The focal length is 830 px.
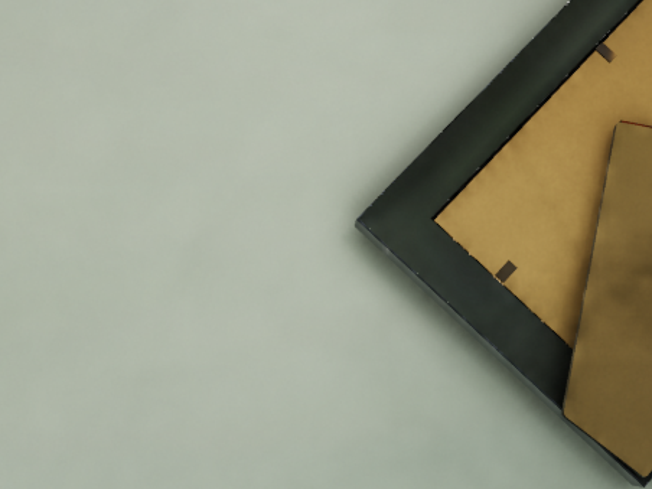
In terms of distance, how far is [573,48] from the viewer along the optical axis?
324 mm

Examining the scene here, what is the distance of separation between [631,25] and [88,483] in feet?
0.888

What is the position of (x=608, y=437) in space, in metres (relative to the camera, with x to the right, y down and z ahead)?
(0.100, 0.068, 0.285)

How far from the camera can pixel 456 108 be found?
331mm

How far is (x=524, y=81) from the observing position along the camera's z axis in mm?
320

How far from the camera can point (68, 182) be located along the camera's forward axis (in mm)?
319

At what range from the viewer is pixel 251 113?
0.327m

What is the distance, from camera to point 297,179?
323 mm

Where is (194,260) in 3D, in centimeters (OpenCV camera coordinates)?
(-4.9, 0.6, 31.5)

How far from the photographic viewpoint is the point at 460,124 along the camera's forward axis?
0.315 meters

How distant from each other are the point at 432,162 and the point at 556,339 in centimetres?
8.1

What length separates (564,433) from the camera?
1.001 ft

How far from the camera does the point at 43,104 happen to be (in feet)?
1.067

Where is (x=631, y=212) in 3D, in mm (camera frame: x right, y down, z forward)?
(115, -12, 306)
